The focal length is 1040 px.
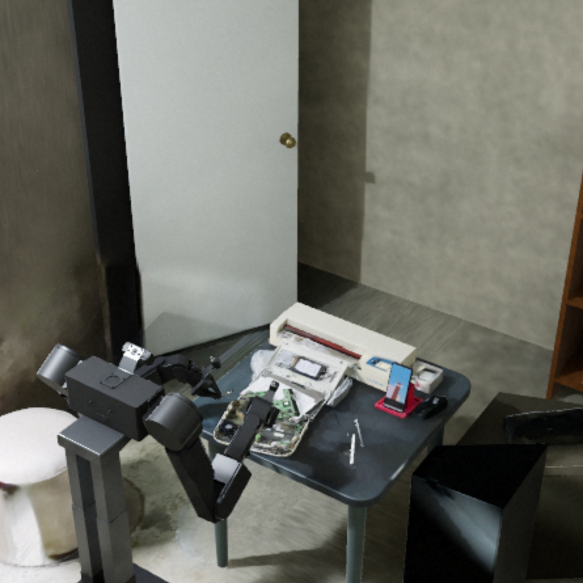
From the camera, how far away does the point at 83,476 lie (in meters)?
2.92

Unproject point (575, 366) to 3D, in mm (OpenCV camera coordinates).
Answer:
(1308, 344, 4759)

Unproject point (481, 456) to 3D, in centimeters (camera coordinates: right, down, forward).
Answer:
(62.7, 54.5, 342.9)

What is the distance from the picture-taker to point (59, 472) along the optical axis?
376.0 cm

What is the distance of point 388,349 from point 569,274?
112.8 cm

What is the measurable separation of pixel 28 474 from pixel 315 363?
108.7 centimetres

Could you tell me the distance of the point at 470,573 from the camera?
11.241 ft

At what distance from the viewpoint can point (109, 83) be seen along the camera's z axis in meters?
4.26

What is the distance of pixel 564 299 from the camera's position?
14.649ft

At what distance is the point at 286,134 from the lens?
4.72m

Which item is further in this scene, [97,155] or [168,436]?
[97,155]

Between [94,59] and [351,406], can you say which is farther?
[94,59]

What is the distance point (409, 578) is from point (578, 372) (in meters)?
1.57

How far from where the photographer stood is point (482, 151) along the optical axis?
4.81 metres

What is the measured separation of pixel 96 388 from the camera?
282.7 cm

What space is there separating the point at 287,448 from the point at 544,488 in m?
0.94

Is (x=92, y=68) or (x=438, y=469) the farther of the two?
(x=92, y=68)
